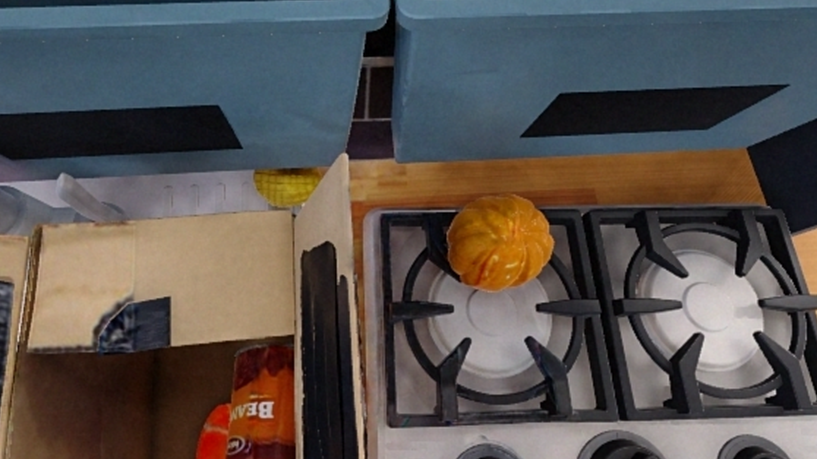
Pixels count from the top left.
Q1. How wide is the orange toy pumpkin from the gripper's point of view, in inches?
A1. About 2.3 inches, judging by the image.

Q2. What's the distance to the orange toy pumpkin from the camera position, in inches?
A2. 9.0 inches from the camera.

